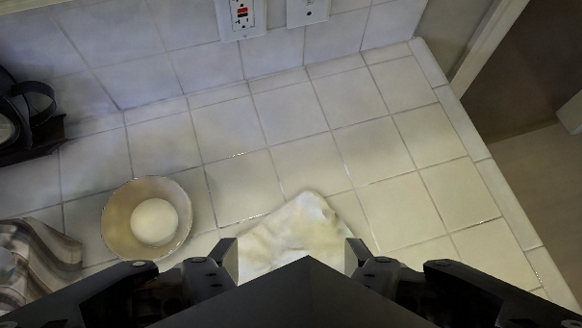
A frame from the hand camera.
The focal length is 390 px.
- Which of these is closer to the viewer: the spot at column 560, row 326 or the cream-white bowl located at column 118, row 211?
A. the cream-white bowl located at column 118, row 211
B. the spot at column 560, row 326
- B.
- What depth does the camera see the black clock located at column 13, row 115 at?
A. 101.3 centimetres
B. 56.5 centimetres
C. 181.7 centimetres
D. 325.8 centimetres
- B.
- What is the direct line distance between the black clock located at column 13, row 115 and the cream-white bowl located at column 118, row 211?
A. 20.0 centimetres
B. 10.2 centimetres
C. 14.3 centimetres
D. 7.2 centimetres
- A.
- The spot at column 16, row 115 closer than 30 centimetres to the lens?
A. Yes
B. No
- B.
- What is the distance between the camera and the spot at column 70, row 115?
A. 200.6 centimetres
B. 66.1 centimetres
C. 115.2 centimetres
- B.
